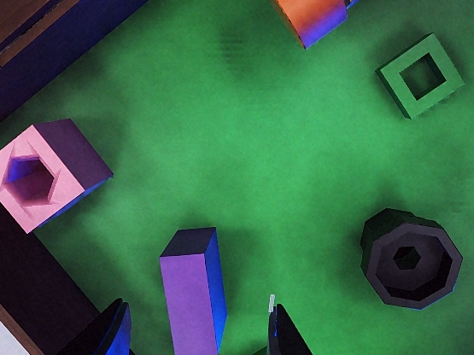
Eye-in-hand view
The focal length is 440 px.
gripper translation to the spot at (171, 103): Left by 17 mm, up by 30 mm, forward by 72 mm
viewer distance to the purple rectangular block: 143 mm
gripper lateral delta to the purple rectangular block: Left by 6 mm
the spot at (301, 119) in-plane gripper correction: Right by 29 mm, up by 26 mm
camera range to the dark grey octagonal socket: 144 mm
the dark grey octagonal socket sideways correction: Right by 74 mm
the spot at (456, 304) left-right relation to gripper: Right
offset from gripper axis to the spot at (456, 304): Right by 90 mm, down by 40 mm
